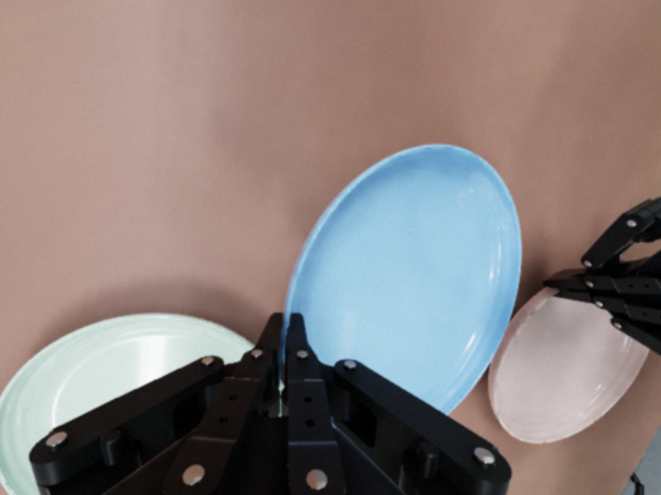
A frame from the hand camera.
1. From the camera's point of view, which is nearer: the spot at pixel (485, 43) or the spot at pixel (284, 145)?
The spot at pixel (284, 145)
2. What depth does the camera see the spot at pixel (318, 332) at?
About 18.2 cm
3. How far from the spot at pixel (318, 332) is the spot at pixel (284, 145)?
About 13.0 cm
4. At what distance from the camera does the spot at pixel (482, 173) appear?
About 21.3 cm
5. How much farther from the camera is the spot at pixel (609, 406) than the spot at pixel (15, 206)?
About 21.3 cm
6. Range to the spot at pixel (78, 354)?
About 18.1 cm
